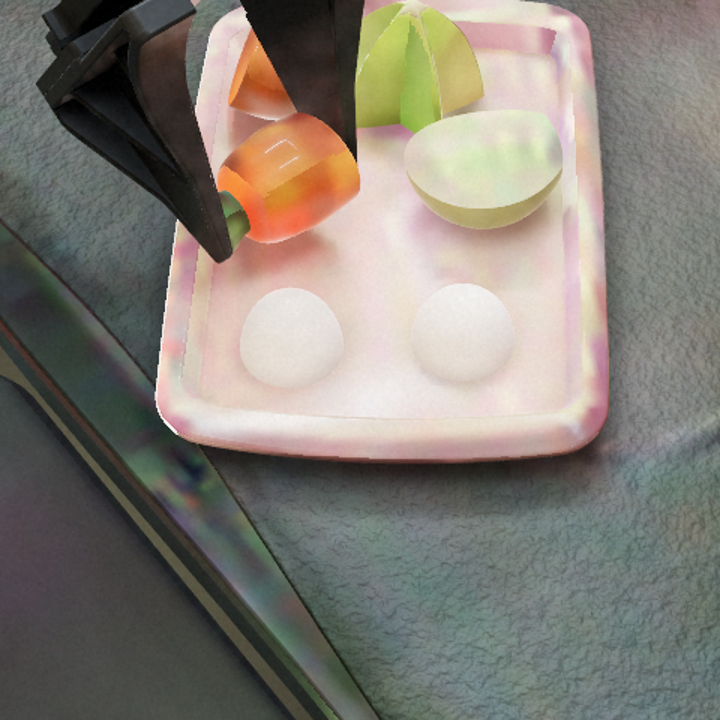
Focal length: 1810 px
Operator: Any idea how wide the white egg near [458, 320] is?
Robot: 3.5 cm
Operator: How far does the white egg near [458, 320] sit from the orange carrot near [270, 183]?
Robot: 7.8 cm
